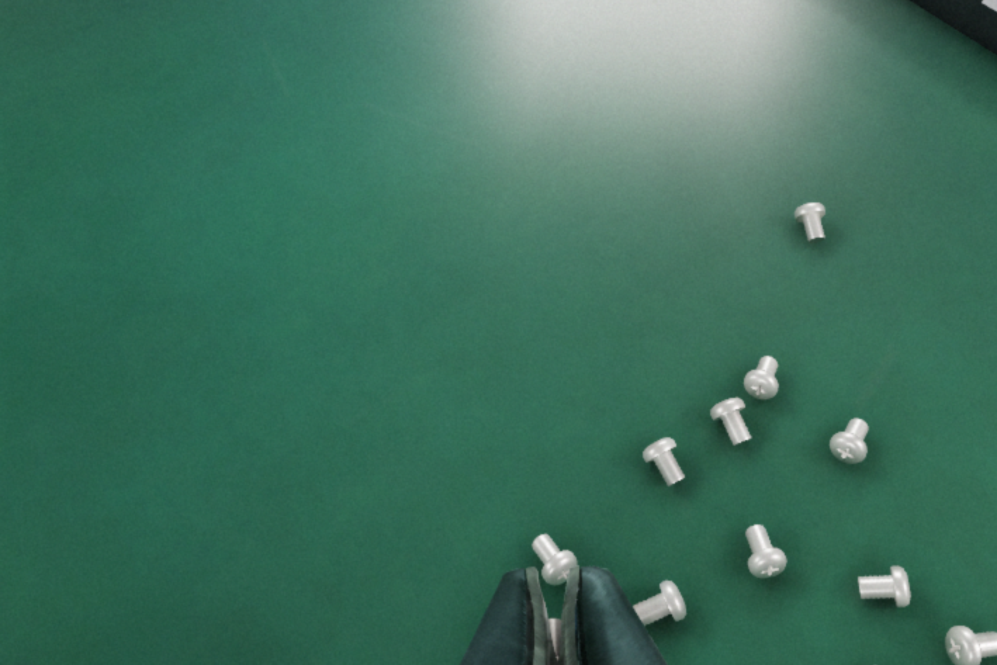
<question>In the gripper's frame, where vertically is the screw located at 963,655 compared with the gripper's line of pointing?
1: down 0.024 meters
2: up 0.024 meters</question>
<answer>1</answer>
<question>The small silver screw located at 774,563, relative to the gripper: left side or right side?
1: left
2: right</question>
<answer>2</answer>
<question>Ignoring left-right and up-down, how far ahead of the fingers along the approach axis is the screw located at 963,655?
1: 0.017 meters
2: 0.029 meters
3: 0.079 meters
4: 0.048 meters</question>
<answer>1</answer>
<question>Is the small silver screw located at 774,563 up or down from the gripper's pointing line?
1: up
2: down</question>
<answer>2</answer>
